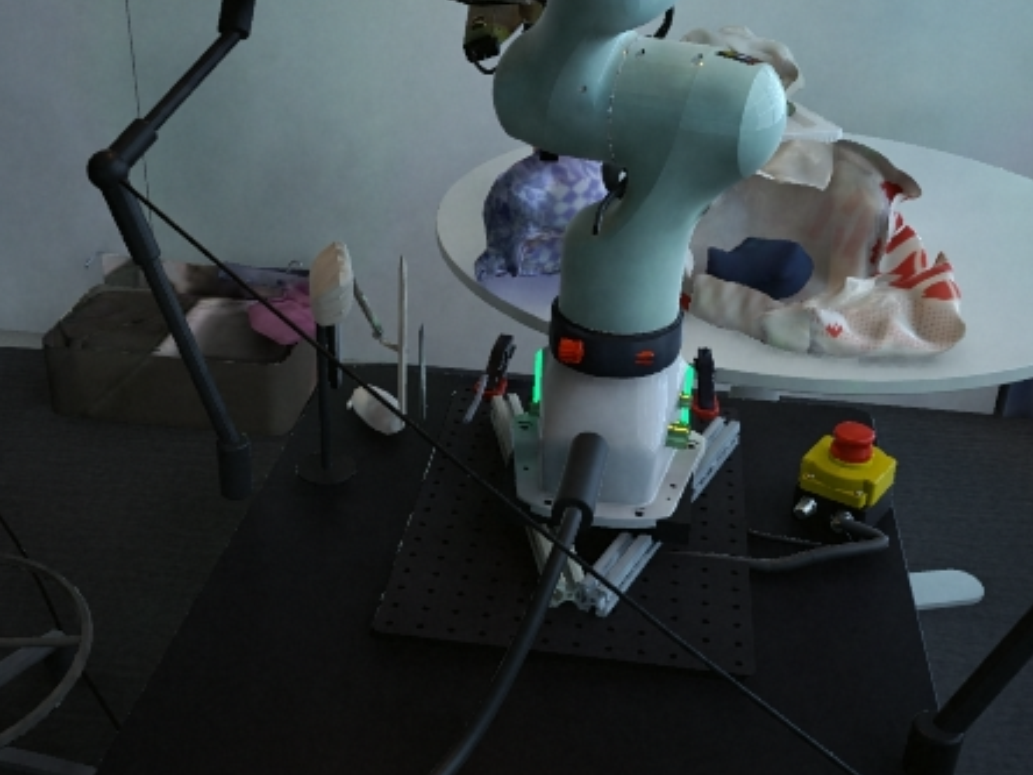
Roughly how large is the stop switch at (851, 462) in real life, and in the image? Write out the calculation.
Real span ≈ 10.6 cm
Edges: (832, 532), (862, 423)
Apparent span = √((862 - 832)² + (532 - 423)²) = 113 px
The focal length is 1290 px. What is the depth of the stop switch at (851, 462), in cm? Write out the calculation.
Depth = focal length · real span / apparent span = 1290 · 10.6 / 113 = 121.0 cm
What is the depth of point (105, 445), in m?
2.778
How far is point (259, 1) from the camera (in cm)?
277.3
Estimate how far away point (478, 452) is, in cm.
131.4
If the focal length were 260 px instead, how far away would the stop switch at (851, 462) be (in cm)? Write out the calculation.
Depth = focal length · real span / apparent span = 260 · 10.6 / 113 = 24.4 cm
